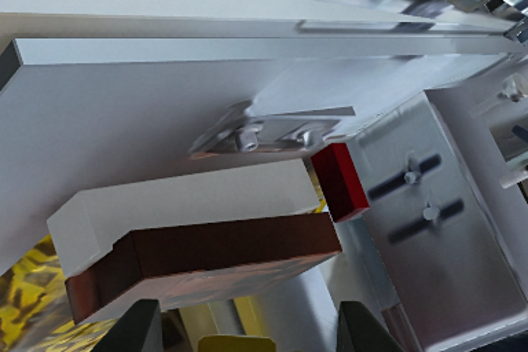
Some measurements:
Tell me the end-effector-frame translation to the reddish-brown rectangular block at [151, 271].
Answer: 0.030 m left, 0.077 m down, 0.109 m forward
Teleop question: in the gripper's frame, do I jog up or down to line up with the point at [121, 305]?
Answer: Down
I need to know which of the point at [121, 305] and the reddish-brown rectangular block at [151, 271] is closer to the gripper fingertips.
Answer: The reddish-brown rectangular block at [151, 271]
